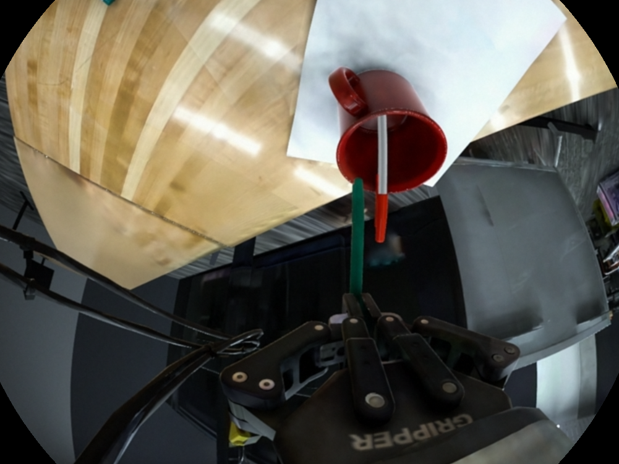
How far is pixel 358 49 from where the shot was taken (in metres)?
0.15

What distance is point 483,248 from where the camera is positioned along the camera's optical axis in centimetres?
88.6

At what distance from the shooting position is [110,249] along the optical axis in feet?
2.12

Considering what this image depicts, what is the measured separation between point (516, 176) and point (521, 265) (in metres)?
0.61

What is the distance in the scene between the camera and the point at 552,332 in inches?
23.76

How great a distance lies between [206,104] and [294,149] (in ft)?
0.38

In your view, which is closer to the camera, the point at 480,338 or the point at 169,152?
the point at 480,338

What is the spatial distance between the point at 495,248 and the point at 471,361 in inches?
43.96

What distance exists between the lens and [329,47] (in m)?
0.15

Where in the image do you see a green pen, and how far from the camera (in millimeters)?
[358, 204], 157 millimeters

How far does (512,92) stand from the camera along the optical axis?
0.15 m

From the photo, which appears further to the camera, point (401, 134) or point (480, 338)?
point (401, 134)

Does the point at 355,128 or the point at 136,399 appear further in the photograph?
the point at 355,128

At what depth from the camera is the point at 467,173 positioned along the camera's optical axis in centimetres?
109.5

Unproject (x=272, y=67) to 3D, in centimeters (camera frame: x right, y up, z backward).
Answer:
(-3.3, 15.0, -17.7)

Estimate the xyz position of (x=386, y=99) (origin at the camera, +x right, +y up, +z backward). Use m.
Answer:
(0.054, 0.092, -0.141)

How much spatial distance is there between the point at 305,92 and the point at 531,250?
130.4 cm

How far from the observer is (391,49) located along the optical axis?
151mm
